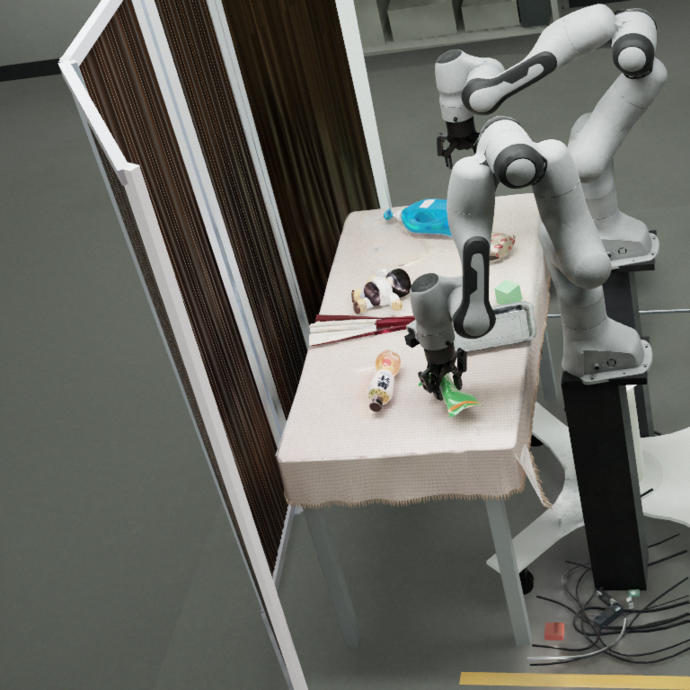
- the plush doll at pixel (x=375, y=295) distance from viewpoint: 13.2 ft
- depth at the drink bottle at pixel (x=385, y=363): 12.2 ft
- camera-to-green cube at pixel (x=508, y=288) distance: 12.8 ft
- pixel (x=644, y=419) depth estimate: 13.9 ft
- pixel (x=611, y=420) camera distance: 11.9 ft
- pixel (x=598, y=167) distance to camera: 12.2 ft
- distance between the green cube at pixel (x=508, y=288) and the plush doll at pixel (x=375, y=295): 1.2 ft
